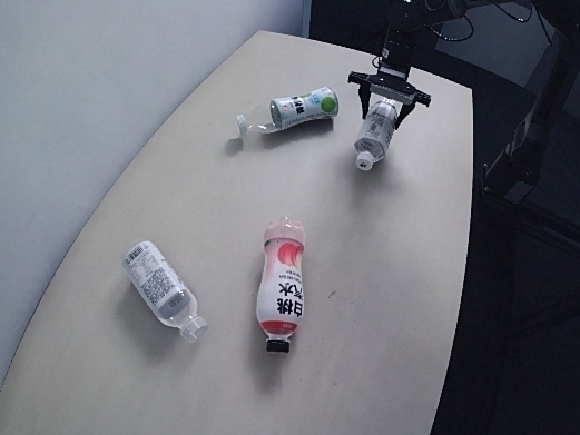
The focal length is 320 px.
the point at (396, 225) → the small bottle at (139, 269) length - 44cm
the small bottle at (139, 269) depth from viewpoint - 44cm
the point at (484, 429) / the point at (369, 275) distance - 36cm
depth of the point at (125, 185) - 60cm
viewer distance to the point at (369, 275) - 51cm
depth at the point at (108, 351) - 43cm
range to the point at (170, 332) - 46cm
